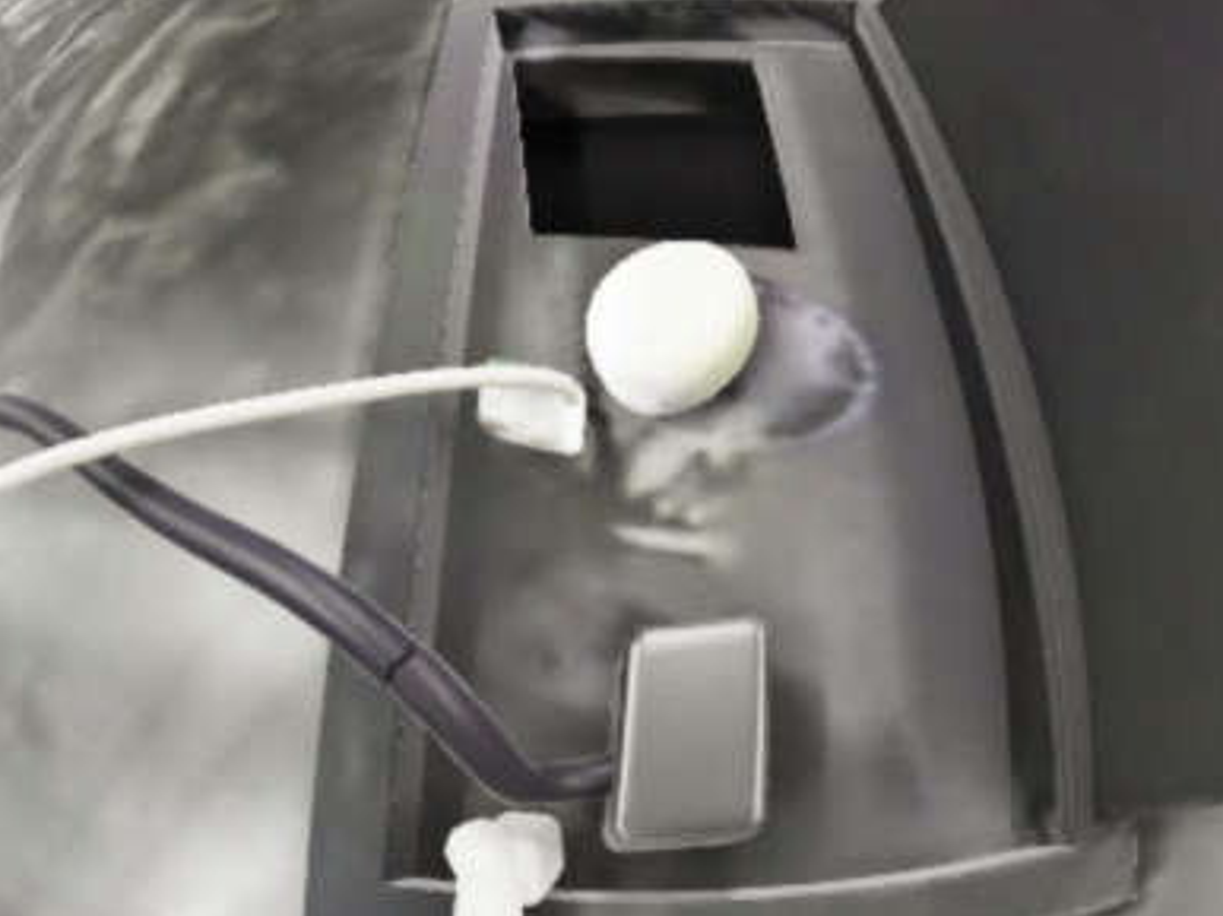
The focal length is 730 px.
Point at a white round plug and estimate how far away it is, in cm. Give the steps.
Pixel: (638, 347)
Edges: (596, 365), (750, 287)
Apparent size = √((750 − 596)² + (365 − 287)²) = 173 px
Real size ≈ 3.1 cm
Depth = focal length × real size / apparent size = 730 × 3.1 / 173 = 13.1 cm
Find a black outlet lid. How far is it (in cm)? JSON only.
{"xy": [1205, 229], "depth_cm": 7.7}
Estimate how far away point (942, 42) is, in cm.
14.1
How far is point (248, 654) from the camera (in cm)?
10.8
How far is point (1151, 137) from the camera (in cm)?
8.7
